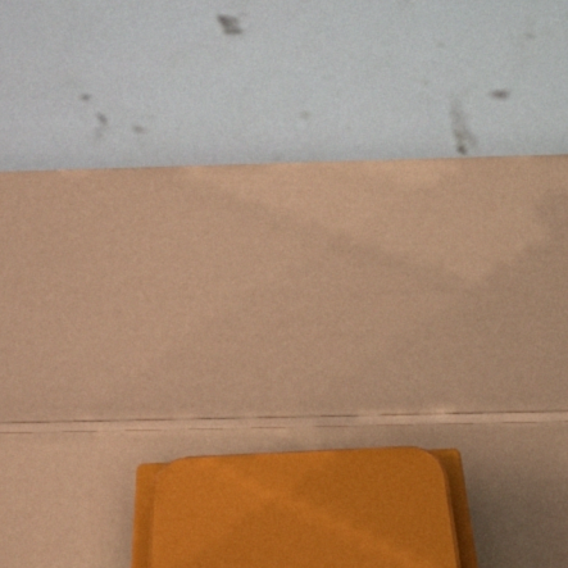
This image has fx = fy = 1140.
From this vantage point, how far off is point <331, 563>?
approximately 9.5 cm
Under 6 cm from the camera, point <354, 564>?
nope
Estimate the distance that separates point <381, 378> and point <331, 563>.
approximately 4.3 cm
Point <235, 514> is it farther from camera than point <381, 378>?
nope
